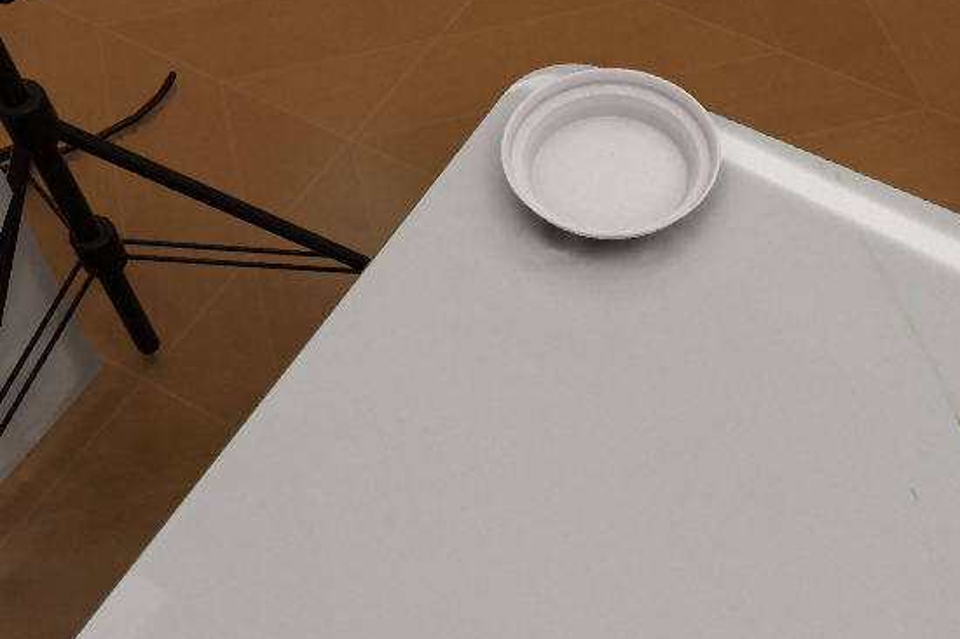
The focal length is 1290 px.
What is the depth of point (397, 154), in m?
1.556
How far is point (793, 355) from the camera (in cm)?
50.9
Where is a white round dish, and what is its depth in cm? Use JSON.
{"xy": [634, 137], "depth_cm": 56.8}
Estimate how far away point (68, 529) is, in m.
1.300
